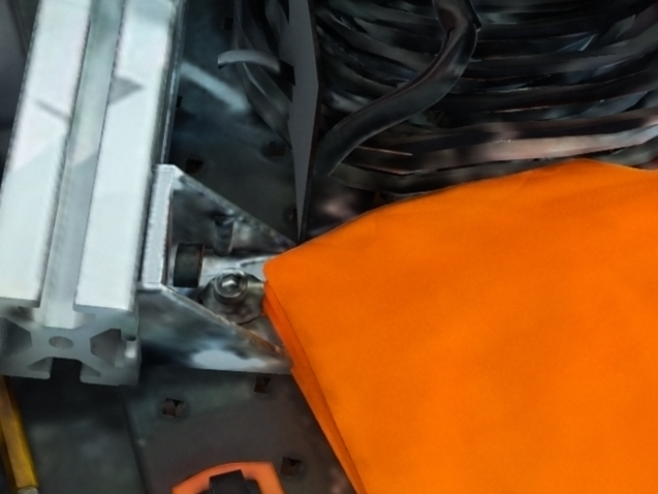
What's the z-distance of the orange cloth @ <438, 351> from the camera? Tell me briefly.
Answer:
Around 16.8 inches.
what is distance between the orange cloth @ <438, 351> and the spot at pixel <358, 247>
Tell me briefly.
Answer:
It comes to 1.5 inches.
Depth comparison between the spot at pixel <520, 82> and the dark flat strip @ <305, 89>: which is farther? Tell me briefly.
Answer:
I think the spot at pixel <520, 82>.
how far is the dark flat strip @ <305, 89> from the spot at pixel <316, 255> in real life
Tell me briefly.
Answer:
~1.8 inches
